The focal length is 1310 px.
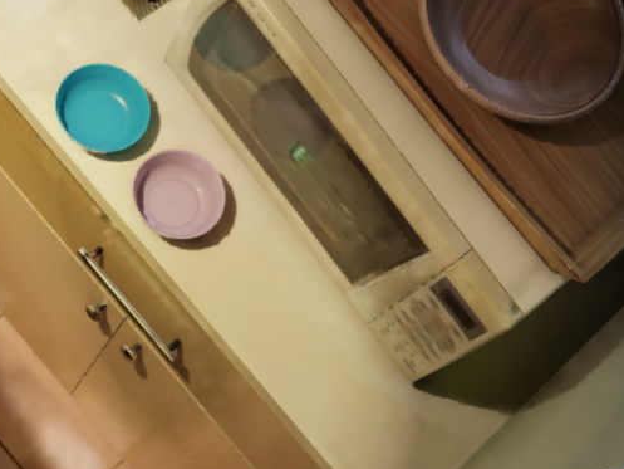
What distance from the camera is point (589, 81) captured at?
4.799 ft

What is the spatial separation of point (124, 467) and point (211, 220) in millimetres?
973

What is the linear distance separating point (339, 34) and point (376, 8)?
0.181 feet

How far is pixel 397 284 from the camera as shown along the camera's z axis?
1.482 metres

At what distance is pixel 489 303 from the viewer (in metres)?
1.392

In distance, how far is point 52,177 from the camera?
1.714 metres

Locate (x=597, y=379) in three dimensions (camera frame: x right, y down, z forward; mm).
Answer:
(328, 166, 1503)

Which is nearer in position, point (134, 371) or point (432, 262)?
point (432, 262)

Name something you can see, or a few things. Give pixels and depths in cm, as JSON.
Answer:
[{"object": "pink bowl", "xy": [192, 194], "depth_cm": 164.5}, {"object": "cream microwave", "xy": [403, 201], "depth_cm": 140.8}, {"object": "blue bowl", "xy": [102, 97], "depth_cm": 164.8}]

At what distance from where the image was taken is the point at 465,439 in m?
1.663

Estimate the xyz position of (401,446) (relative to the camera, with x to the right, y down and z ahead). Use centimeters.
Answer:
(11.2, 26.6, 163.2)

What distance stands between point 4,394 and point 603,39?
1.398 metres

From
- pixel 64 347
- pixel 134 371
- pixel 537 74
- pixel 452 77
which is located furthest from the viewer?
pixel 64 347

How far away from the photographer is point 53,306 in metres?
2.071

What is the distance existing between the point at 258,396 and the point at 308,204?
0.844ft

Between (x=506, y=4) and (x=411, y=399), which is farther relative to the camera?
(x=411, y=399)

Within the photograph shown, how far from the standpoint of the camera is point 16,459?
7.838ft

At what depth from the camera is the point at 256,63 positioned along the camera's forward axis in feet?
4.863
